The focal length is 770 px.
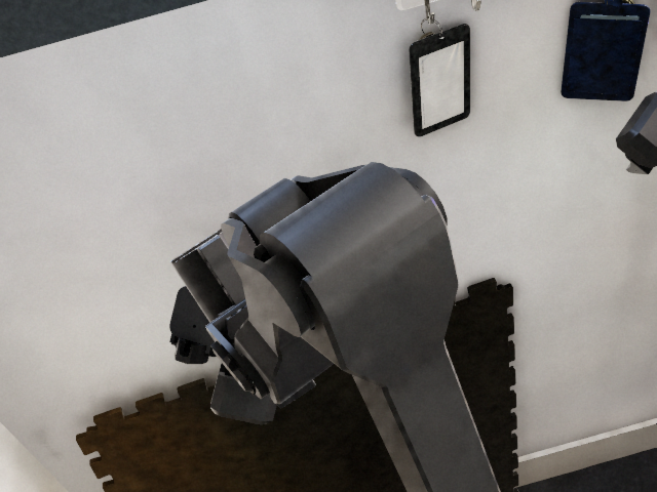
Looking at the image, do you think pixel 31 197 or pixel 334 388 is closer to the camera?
pixel 31 197

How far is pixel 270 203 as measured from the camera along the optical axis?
39.8 centimetres

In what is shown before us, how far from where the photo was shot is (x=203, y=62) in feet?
2.316

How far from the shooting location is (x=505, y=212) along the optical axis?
93.0 centimetres

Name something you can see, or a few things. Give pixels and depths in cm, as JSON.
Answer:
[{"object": "dark card holder", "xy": [595, 73], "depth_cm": 78.3}]

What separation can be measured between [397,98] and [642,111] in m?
0.232

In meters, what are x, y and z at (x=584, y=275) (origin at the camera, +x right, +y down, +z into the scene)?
(0.350, 0.040, 1.050)

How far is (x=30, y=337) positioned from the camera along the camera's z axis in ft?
3.005

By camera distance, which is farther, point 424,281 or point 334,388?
point 334,388

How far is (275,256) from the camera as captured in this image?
1.067ft

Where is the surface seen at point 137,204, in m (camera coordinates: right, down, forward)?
(-0.201, -0.044, 0.807)

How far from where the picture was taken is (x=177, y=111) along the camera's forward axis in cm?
73.7

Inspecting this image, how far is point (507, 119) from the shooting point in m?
0.828

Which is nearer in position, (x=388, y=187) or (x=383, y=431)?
(x=388, y=187)

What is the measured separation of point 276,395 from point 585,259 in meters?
0.619

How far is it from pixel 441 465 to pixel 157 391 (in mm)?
719

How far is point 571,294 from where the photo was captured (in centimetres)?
107.5

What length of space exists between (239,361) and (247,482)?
668 mm
